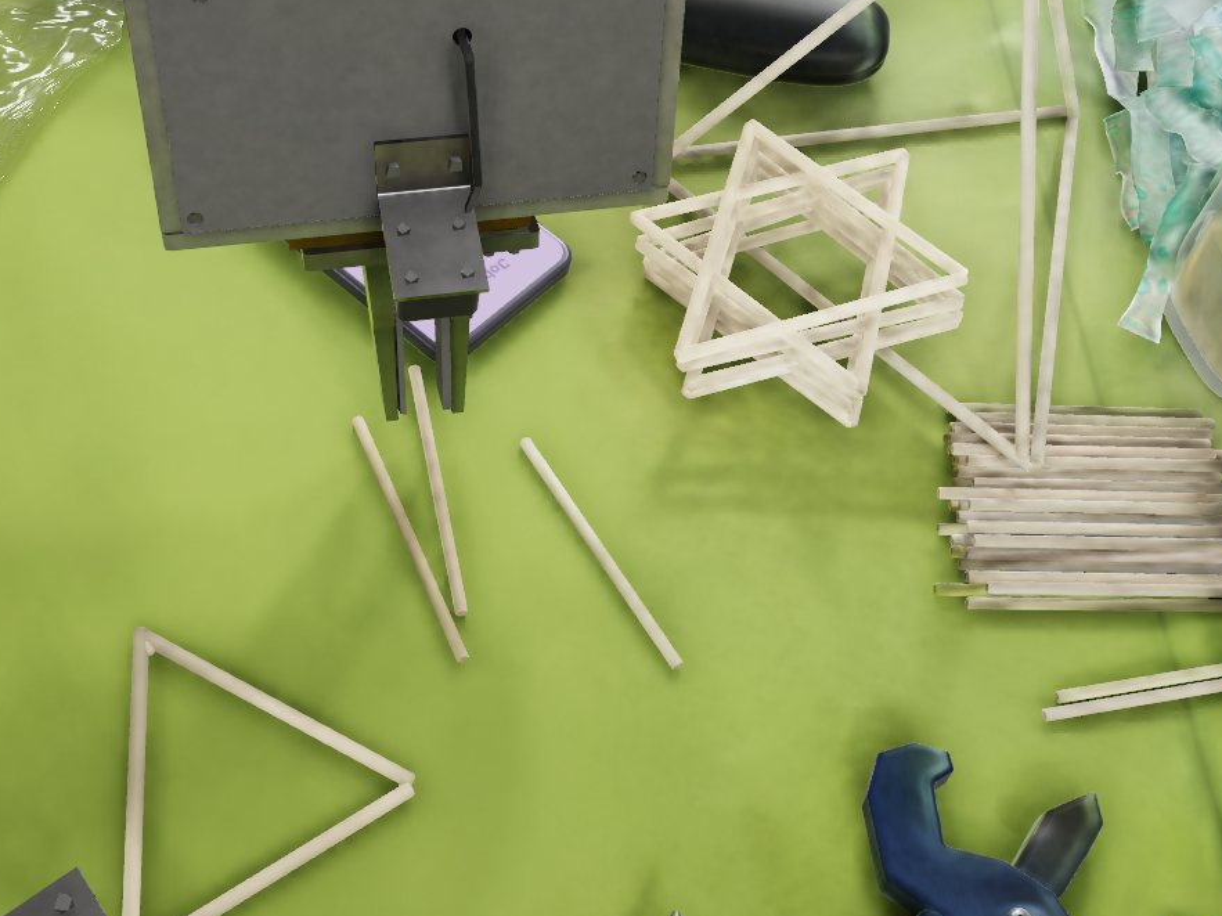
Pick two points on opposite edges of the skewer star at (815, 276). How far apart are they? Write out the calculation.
Physical size ~ 12.0 cm
Opposite edges: (636, 243), (962, 303)
Size in the image = sqrt((962 - 636)**2 + (303 - 243)**2) = 331 px
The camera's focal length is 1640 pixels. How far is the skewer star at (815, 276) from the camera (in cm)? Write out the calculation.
Depth = focal length * physical size / size in the image = 1640 * 12.0 / 331 = 59.5 cm
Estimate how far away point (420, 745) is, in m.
0.51
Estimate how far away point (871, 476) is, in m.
0.59
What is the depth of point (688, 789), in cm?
51.4
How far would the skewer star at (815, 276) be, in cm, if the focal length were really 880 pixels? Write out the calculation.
Depth = focal length * physical size / size in the image = 880 * 12.0 / 331 = 31.9 cm
